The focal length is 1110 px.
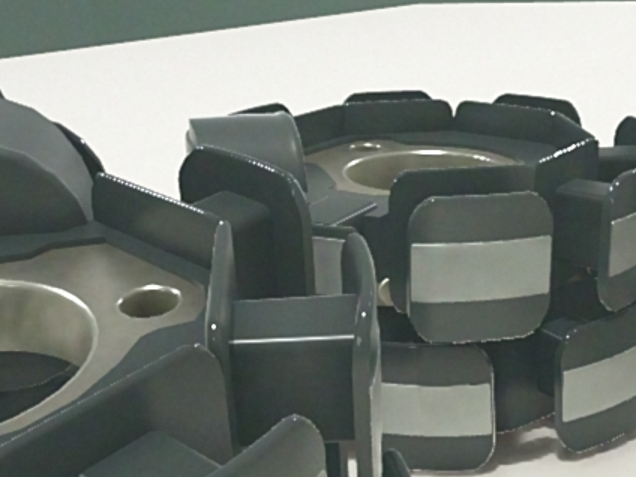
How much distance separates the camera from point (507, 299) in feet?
0.534

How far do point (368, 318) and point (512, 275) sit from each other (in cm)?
6.7

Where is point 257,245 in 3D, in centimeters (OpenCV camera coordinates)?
(-0.7, 0.1, 13.1)

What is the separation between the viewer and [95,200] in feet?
0.428

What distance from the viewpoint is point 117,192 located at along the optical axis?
127mm

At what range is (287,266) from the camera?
5.21 inches

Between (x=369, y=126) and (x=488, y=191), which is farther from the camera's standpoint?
(x=369, y=126)

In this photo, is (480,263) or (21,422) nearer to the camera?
(21,422)

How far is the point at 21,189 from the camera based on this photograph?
0.421 feet

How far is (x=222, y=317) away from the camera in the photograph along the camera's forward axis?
10.0cm

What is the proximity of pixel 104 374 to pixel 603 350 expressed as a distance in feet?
0.320

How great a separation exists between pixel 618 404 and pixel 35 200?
0.102m

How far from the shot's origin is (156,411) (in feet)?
0.302

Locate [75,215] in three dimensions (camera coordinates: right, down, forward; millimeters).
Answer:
(-28, -3, 131)

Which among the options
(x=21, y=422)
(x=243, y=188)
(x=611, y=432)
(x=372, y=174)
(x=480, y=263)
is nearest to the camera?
(x=21, y=422)

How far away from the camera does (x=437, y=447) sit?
0.579 ft

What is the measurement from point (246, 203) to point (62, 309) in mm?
26

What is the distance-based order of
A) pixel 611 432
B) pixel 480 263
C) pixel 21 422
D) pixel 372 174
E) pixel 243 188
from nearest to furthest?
1. pixel 21 422
2. pixel 243 188
3. pixel 480 263
4. pixel 611 432
5. pixel 372 174

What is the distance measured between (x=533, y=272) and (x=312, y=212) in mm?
35

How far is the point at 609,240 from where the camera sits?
0.168 metres

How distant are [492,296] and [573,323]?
0.031 metres

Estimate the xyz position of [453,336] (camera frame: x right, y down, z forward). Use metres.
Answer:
(0.020, 0.015, 0.164)

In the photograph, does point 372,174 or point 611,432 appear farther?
point 372,174
